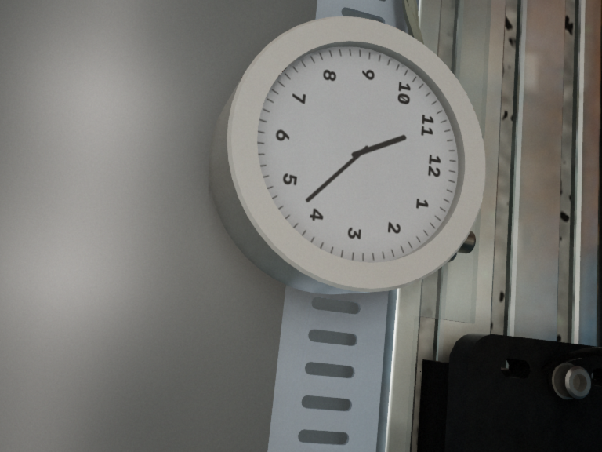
<question>From the viewpoint of this shot, is the spot at (568, 118) under 0.2 meters away? (Y/N)</question>
<answer>N</answer>
<question>From the viewpoint of this shot, is the white round clock at (322, 173) under 0.067 meters away? (Y/N)</question>
<answer>N</answer>
<question>From the viewpoint of this shot, is the spot at (301, 202) under 0.07 meters away? (Y/N)</question>
<answer>N</answer>
<question>From the viewpoint of this shot, is the spot at (407, 20) under 0.09 meters away? (Y/N)</question>
<answer>N</answer>
<question>From the viewpoint of this shot, is the spot at (281, 224) under 0.27 meters away? (Y/N)</question>
<answer>Y</answer>
<question>From the viewpoint of this shot, is the spot at (308, 167) under 0.07 meters away? (Y/N)</question>
<answer>N</answer>
<question>How far from the camera would you say the spot at (558, 27) is (m)? Number only.</question>
<answer>0.247</answer>
<question>Does the spot at (427, 64) sit beyond the 0.12 meters mark from the camera? (Y/N)</question>
<answer>Y</answer>
